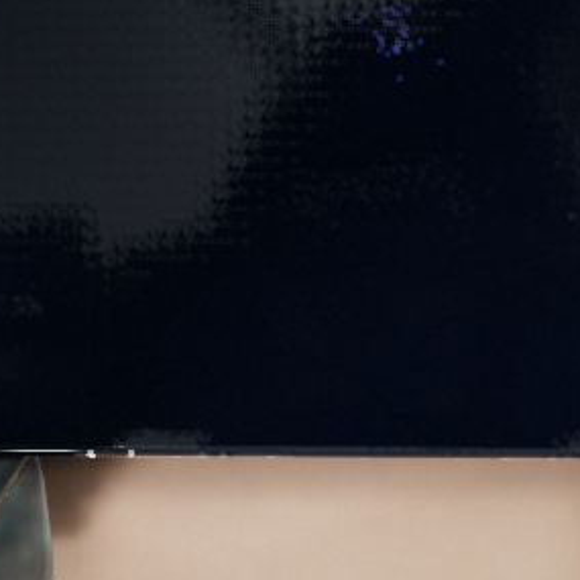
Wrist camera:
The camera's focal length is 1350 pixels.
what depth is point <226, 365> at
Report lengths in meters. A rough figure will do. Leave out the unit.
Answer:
0.15
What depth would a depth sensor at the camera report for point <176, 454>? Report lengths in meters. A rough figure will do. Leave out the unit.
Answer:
0.15
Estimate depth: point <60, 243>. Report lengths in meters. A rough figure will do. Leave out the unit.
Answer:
0.15
